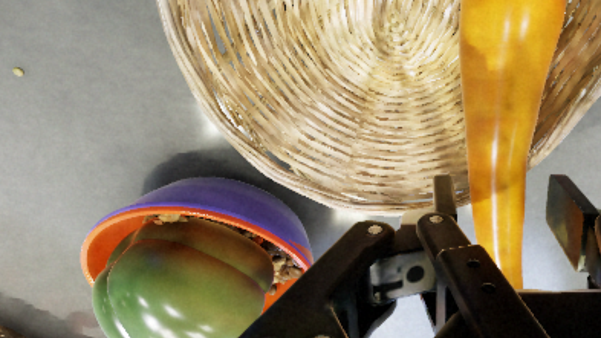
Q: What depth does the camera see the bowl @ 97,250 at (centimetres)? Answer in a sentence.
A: The bowl @ 97,250 sits 28.4cm from the camera.
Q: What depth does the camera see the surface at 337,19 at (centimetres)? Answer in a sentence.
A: The surface at 337,19 sits 18.5cm from the camera.
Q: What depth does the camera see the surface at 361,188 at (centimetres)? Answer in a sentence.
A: The surface at 361,188 sits 19.1cm from the camera.
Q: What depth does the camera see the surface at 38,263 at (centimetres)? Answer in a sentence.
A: The surface at 38,263 sits 38.7cm from the camera.
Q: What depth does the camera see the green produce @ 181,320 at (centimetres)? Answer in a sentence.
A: The green produce @ 181,320 sits 23.5cm from the camera.
